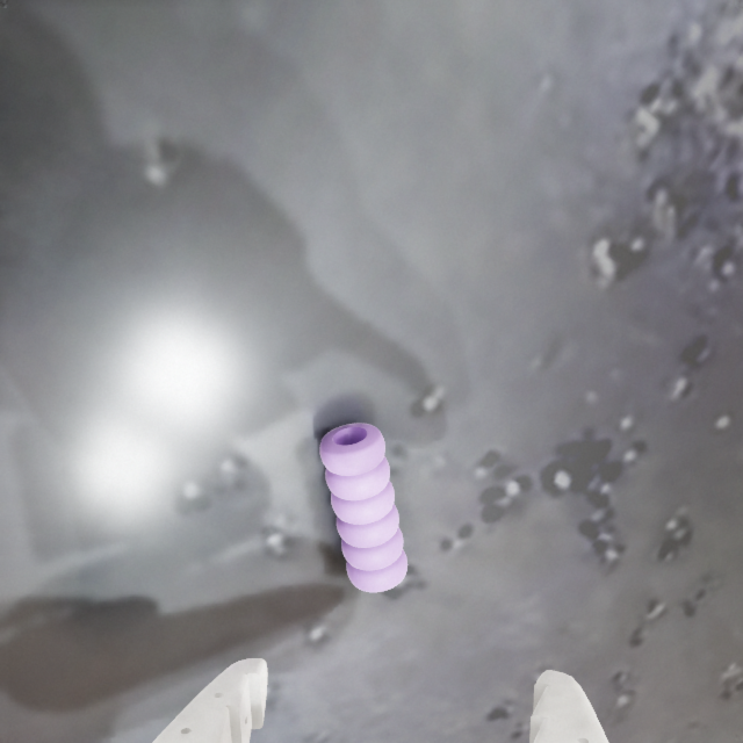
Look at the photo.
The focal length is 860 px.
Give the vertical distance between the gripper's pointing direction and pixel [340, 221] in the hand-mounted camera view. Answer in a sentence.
Relative to where the jaws point in the wrist view, pixel [340, 221] is 0.078 meters up.

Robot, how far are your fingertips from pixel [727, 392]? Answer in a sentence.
From the end effector fingertips to pixel [727, 392] it is 0.125 meters.

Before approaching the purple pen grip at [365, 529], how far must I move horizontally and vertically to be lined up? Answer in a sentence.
For the TCP to aim directly at the purple pen grip at [365, 529], the required in-plane correction is 0.004 meters to the right and 0.012 meters up.

